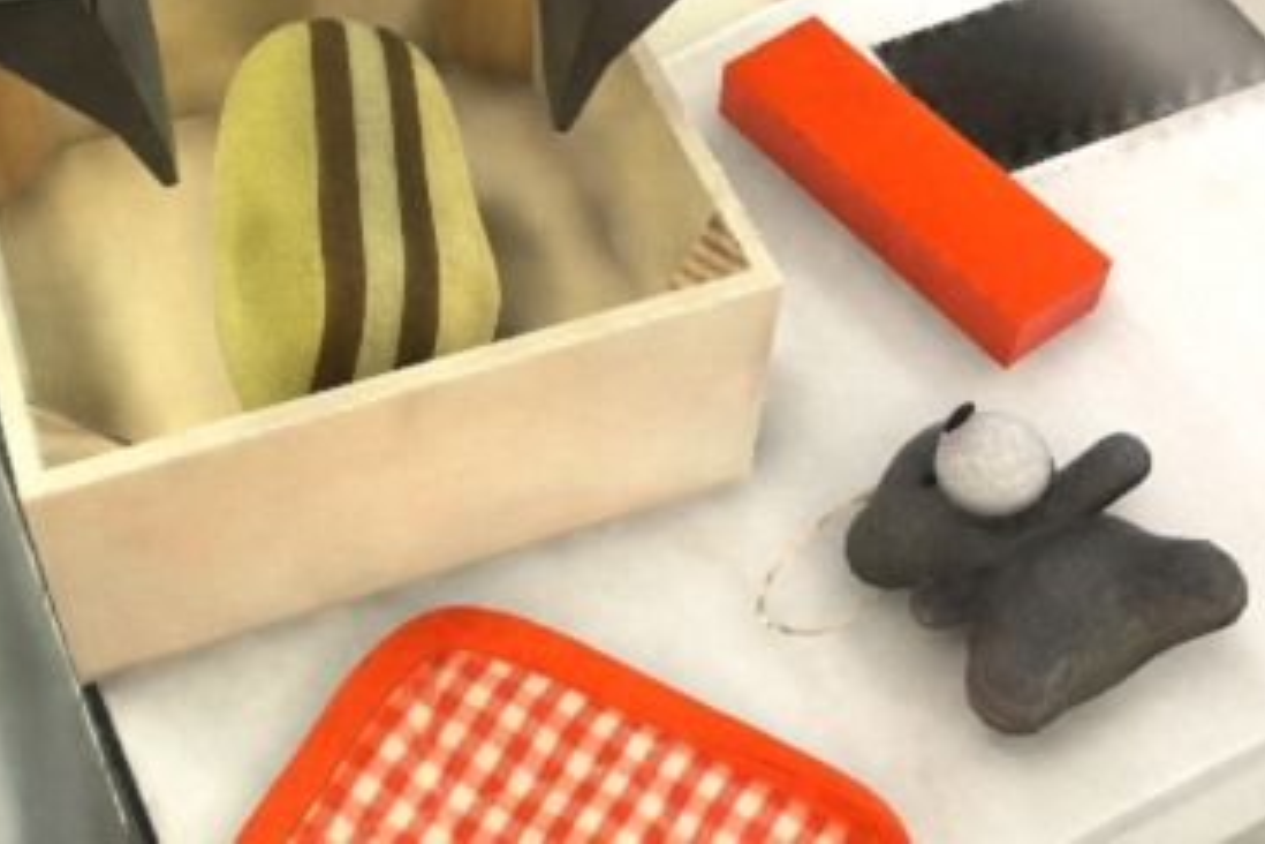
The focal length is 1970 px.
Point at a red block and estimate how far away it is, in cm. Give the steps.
Pixel: (800, 98)
Edge pixels: (750, 50), (1070, 324)
Apparent size = sqrt((1070 - 750)^2 + (324 - 50)^2) = 421 px
Physical size ≈ 9.3 cm
Depth = focal length * physical size / apparent size = 1970 * 9.3 / 421 = 43.5 cm
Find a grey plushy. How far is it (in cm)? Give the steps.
Pixel: (1031, 562)
Edge pixels: (893, 456), (1086, 701)
Apparent size = sqrt((1086 - 893)^2 + (701 - 456)^2) = 312 px
Physical size ≈ 5.4 cm
Depth = focal length * physical size / apparent size = 1970 * 5.4 / 312 = 34.1 cm
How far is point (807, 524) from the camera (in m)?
0.378
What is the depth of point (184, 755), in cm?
34.7
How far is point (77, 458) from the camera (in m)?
0.313
